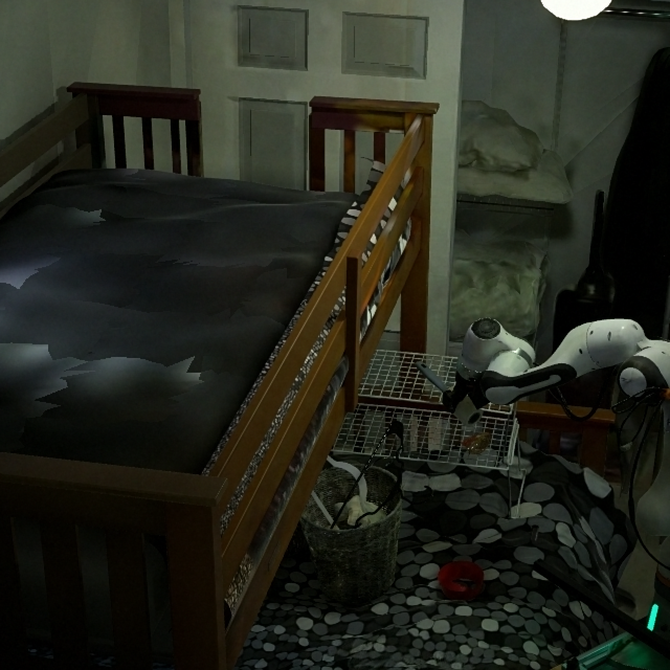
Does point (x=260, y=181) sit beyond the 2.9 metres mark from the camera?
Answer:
Yep.
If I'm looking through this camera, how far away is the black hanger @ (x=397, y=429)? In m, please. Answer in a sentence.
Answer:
From the lens, the black hanger @ (x=397, y=429) is about 3.74 metres away.
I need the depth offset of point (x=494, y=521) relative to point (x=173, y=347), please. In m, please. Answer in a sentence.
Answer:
From the camera, point (x=494, y=521) is more distant than point (x=173, y=347) by 1.06 metres.
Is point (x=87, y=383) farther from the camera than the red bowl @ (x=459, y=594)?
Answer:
Nope.
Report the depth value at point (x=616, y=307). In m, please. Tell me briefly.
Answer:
Along the camera's viewing axis, point (x=616, y=307) is 5.41 metres out.
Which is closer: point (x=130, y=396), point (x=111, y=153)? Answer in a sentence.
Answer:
When point (x=130, y=396) and point (x=111, y=153) are compared by distance to the camera, the closer is point (x=130, y=396).
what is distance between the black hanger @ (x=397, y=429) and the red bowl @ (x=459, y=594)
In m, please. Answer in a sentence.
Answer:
A string stretched from the black hanger @ (x=397, y=429) to the red bowl @ (x=459, y=594) would measure 0.45 metres.
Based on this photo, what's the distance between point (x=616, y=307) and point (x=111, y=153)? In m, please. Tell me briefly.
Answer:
The Euclidean distance from point (x=616, y=307) to point (x=111, y=153) measures 2.01 metres.
